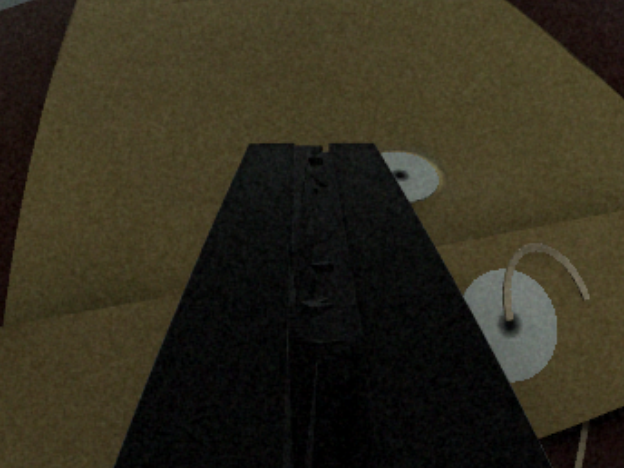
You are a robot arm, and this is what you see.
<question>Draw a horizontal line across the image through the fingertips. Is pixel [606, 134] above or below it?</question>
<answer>above</answer>
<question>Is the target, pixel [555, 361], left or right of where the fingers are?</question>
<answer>right</answer>
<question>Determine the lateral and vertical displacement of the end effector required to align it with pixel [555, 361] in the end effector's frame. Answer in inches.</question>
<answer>right by 2.1, then down by 1.5</answer>
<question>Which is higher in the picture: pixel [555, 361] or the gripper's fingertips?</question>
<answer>the gripper's fingertips</answer>
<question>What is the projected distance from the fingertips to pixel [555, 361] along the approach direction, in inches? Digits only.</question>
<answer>0.6</answer>
